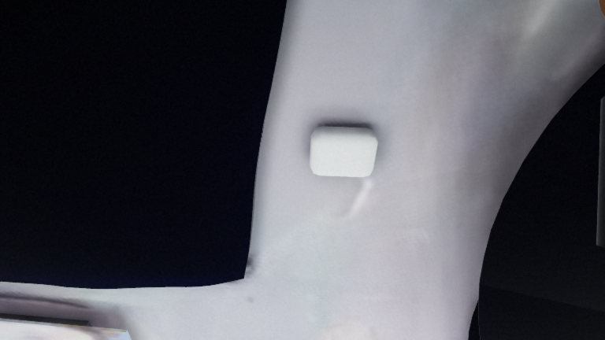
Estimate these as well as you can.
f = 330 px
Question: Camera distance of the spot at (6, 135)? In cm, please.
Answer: 17.0 centimetres

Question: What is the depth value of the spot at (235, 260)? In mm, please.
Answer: 219 millimetres

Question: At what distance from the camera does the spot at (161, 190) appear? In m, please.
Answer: 0.188 metres

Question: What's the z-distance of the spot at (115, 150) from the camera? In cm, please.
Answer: 17.4 centimetres

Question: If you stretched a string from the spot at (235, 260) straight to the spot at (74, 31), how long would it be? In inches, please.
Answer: 5.9 inches

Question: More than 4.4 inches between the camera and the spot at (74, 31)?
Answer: yes

